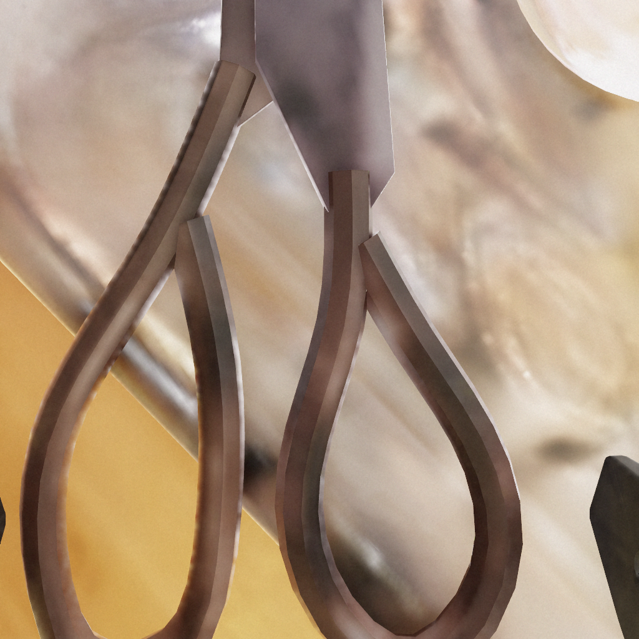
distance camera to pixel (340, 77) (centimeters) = 9.9
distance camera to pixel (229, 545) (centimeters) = 10.2
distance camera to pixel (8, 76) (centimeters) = 11.1
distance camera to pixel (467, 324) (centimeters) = 15.8
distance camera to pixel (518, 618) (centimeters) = 12.5
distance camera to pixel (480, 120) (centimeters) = 15.6
